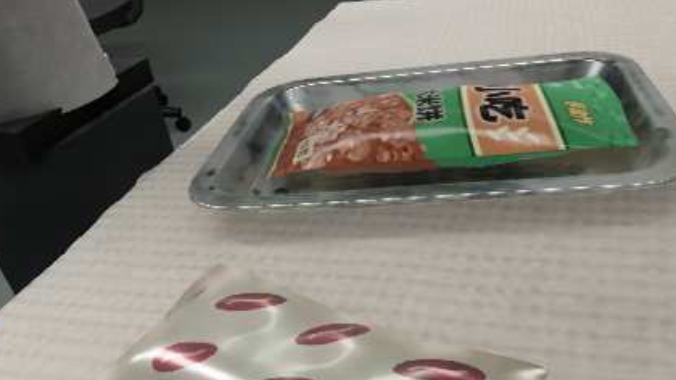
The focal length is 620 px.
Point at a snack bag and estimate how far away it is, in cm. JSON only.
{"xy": [340, 131], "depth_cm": 36.2}
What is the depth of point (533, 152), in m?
0.33
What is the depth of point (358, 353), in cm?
19.4
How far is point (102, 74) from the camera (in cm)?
53.8
